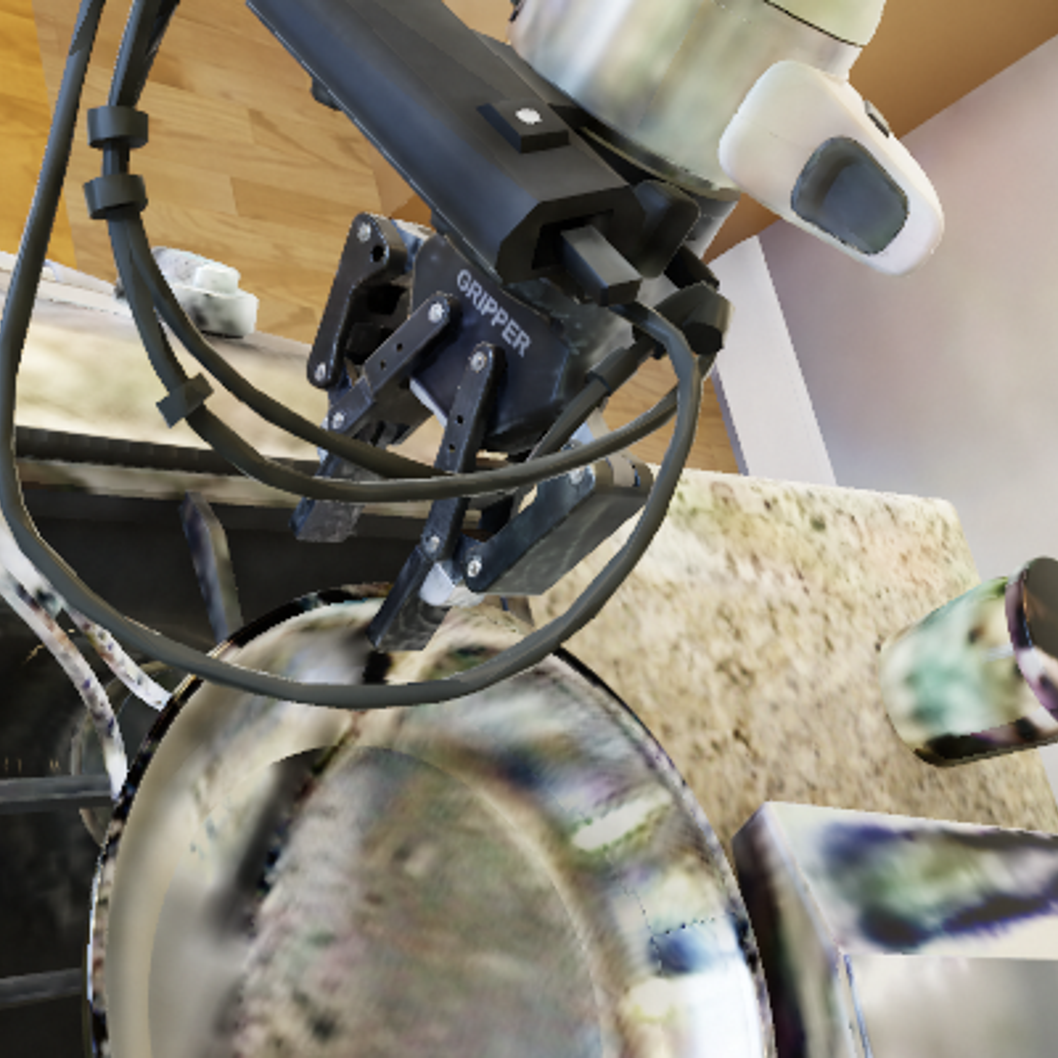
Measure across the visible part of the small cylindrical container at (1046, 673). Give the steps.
Physical span ≈ 8.5 cm
Opposite edges: (961, 595), (1038, 748)
Apparent span = √((1038 − 961)² + (748 − 595)²) = 171 px
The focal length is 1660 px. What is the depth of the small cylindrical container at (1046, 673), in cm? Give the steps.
Depth = focal length × physical span / apparent span = 1660 × 8.5 / 171 = 82.5 cm
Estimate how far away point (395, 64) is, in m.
0.40
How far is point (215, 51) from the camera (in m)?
2.14
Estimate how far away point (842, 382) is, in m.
2.39
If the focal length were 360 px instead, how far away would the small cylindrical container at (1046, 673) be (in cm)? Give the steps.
Depth = focal length × physical span / apparent span = 360 × 8.5 / 171 = 17.9 cm
